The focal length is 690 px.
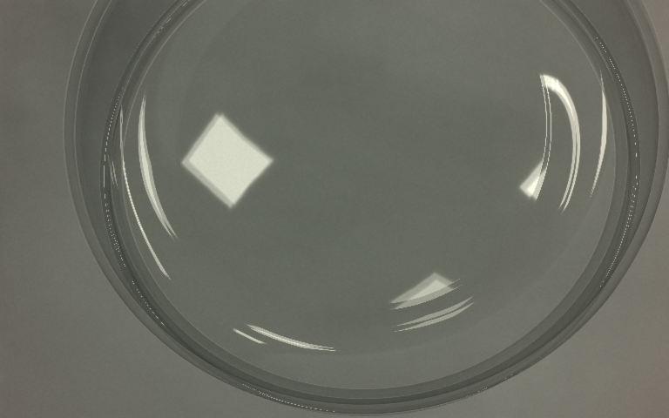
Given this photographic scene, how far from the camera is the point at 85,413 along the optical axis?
14.2 centimetres

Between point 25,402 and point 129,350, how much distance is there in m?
0.026

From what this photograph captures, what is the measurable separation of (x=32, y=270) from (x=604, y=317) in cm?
10.7

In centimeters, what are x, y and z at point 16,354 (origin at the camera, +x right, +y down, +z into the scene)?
(-6.2, 2.8, 13.5)

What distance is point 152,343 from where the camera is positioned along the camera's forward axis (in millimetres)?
134

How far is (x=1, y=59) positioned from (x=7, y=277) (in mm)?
41

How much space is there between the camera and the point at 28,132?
0.116 m

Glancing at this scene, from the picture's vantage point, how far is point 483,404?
0.140 meters

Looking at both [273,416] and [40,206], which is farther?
[273,416]

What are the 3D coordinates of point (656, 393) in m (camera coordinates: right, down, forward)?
(0.064, 0.037, 0.139)

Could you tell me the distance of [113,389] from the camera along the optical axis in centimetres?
13.9

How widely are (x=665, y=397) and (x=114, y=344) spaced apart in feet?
0.360

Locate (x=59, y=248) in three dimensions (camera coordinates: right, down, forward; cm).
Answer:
(-5.0, 0.7, 12.5)

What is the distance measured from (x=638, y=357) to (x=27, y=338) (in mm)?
118

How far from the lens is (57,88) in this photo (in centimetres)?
11.2

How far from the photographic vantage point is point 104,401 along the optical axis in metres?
0.140

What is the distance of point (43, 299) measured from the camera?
5.11 inches

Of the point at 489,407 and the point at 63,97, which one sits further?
the point at 489,407

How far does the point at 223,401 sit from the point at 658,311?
0.086 meters

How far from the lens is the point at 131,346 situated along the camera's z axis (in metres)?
0.134

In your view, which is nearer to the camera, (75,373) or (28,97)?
(28,97)
